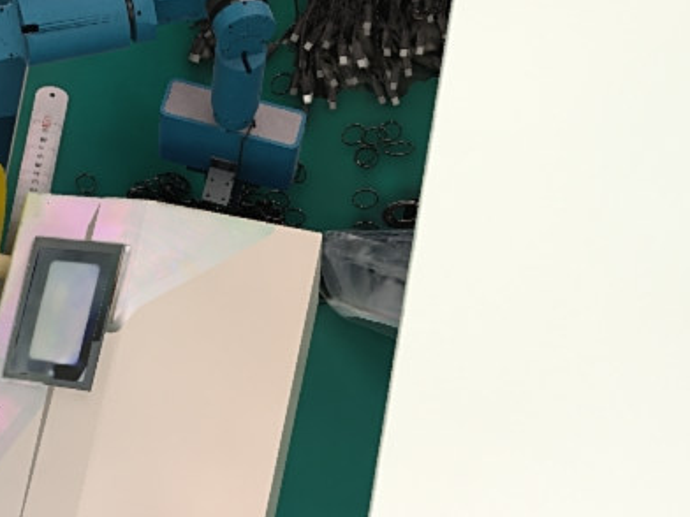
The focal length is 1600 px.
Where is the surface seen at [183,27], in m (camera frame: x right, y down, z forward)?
(-0.184, -0.263, 1.832)

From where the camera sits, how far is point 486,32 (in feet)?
3.910

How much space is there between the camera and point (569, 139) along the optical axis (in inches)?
46.29

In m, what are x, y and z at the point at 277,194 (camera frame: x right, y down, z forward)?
(-0.076, -0.072, 1.791)

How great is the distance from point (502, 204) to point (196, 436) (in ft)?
1.368

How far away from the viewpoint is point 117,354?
4.751ft

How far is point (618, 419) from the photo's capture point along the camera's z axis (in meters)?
1.129

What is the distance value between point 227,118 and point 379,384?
363mm

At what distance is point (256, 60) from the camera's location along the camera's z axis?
4.918 feet

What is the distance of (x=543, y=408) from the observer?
44.41 inches

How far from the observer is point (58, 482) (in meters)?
1.429

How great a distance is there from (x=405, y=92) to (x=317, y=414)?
38.2 cm

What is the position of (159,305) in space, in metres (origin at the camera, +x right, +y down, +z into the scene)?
(-0.170, 0.043, 1.461)

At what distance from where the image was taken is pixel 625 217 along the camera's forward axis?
1164mm

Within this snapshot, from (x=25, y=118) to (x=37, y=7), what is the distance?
1.324ft

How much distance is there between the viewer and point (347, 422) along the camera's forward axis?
5.694 feet
